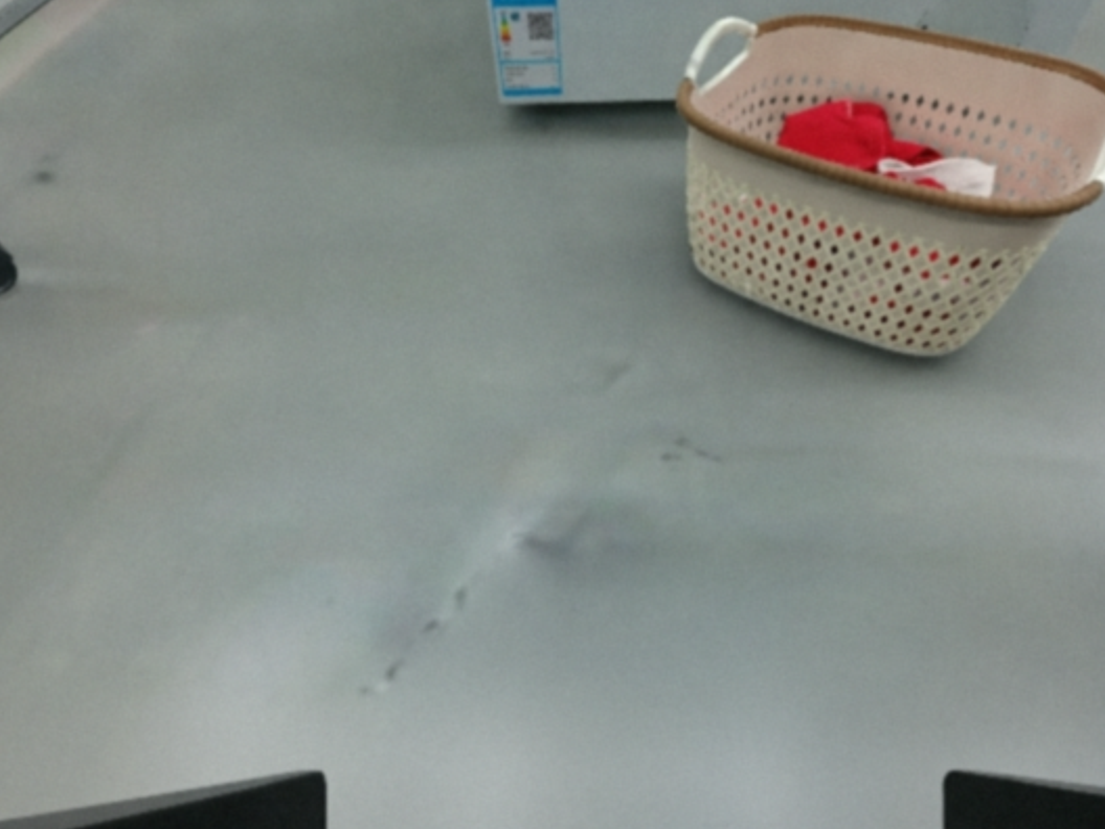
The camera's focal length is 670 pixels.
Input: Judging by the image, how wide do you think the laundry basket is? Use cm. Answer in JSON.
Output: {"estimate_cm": 25.0}
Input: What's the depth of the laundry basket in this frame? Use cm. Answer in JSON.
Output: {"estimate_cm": 53.4}
